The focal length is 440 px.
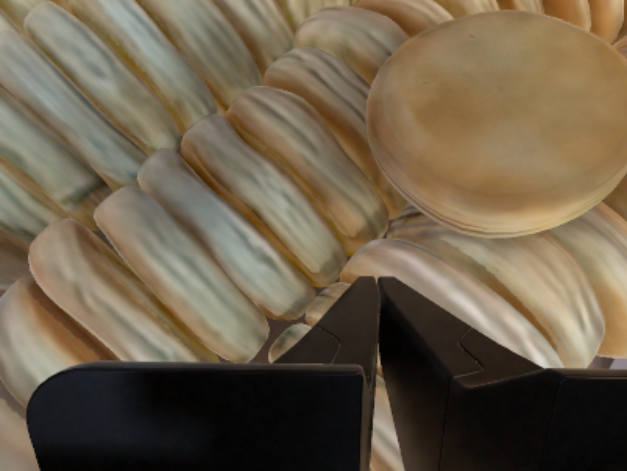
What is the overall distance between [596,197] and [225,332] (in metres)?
0.137

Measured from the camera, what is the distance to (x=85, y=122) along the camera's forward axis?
0.666 feet

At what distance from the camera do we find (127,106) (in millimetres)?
210

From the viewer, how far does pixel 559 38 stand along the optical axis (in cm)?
16.5

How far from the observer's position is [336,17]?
0.209 meters

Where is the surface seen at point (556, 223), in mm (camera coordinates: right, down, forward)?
(80, -4, 145)

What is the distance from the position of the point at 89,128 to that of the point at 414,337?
0.188 m

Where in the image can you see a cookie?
(234, 315)

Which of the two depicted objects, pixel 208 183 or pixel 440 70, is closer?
pixel 440 70

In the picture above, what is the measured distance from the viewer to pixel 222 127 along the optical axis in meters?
0.192

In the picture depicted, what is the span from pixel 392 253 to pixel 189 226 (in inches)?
3.08

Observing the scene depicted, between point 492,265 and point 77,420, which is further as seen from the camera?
point 492,265

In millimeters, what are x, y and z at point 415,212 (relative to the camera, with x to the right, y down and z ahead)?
(42, -9, 181)

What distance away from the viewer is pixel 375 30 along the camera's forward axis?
0.653ft

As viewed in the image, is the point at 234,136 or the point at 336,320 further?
the point at 234,136

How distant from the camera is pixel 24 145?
0.194 metres

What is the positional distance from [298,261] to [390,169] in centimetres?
6.2

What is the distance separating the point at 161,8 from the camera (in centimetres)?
21.4
